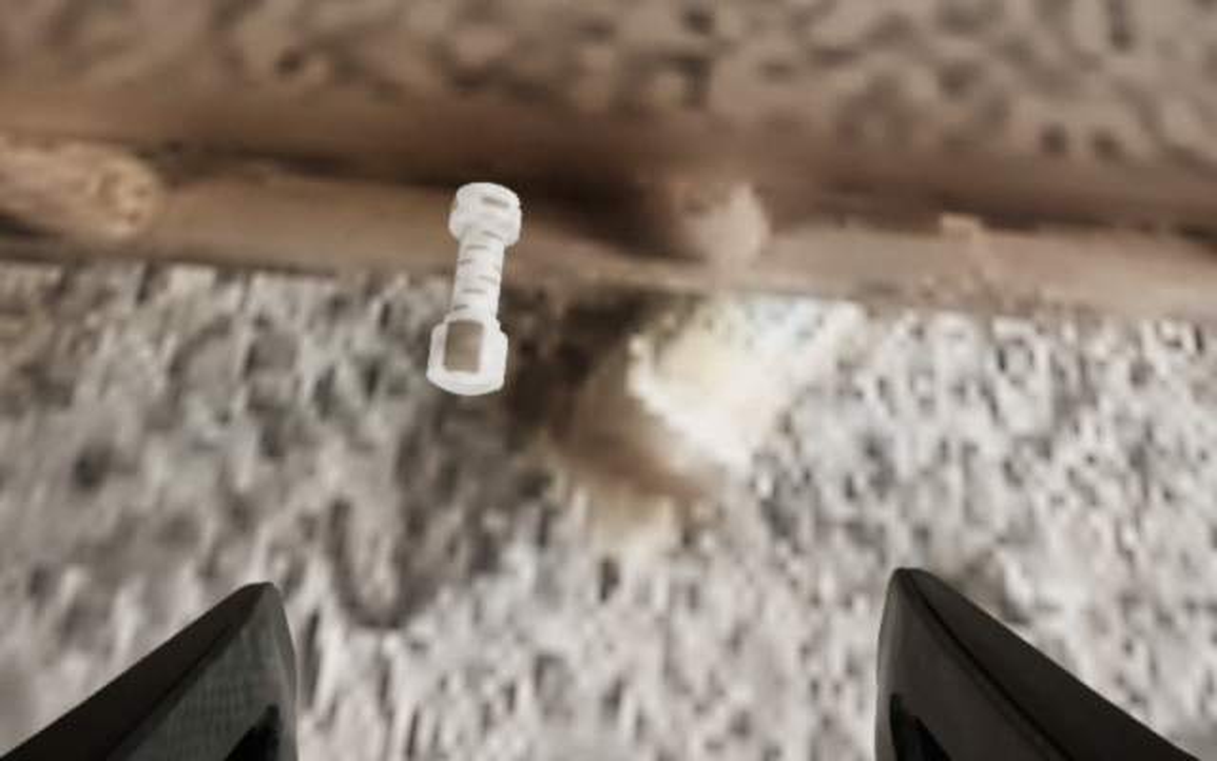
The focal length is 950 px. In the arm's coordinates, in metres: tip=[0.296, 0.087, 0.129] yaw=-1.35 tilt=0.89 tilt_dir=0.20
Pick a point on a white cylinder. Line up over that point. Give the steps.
White cylinder: pixel (463, 370)
Spot straight below the gripper: (579, 686)
Offset right in the image ≈ -0.027 m
Offset up in the image ≈ 0.073 m
Image right, in the arm's axes = (cos(yaw), sin(yaw)) = (cos(-1.35), sin(-1.35)) = (0.219, -0.976)
Image up, in the arm's axes = (-sin(yaw), cos(yaw)) = (0.976, 0.219)
Move = offset right * image right + offset up * image up = -0.027 * (0.219, -0.976) + 0.073 * (0.976, 0.219) = (0.065, 0.042) m
New position = tip + move = (0.296, 0.087) + (0.065, 0.042) = (0.361, 0.129) m
Distance to move = sqrt(0.065^2 + 0.042^2) = 0.077 m
Lined up before the move (within 0.02 m)? 0.077 >= 0.02, so no
